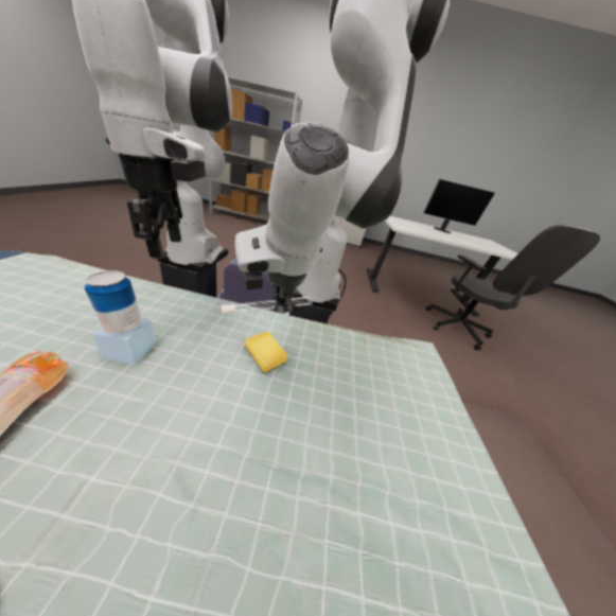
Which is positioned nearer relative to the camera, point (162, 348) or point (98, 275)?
point (98, 275)

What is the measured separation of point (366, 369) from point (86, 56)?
2.345 feet

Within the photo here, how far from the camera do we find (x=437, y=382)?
0.602 m

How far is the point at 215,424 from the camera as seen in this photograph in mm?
398

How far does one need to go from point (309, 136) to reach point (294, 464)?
461 millimetres

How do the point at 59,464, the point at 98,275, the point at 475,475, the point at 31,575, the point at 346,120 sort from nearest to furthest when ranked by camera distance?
1. the point at 31,575
2. the point at 59,464
3. the point at 98,275
4. the point at 475,475
5. the point at 346,120

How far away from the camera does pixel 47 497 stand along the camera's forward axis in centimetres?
28.6

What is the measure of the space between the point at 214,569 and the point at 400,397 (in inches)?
17.07

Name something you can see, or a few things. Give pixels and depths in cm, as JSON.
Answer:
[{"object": "yellow sponge", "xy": [266, 362], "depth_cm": 49.7}, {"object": "light blue cube", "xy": [130, 345], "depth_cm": 43.1}, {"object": "plastic bottle", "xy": [4, 398], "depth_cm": 31.7}]

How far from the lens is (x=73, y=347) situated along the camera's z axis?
456mm

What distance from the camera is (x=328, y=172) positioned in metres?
0.219

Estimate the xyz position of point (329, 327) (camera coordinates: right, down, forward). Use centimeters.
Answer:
(6.5, 5.9, 69.4)

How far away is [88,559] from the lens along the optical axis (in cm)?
25.7

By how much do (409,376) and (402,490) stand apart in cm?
27.2

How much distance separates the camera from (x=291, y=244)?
0.970ft

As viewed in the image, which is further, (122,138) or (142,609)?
(122,138)

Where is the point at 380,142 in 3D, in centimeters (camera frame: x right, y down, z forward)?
(10.7, -24.7, 32.6)

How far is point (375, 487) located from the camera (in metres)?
0.375
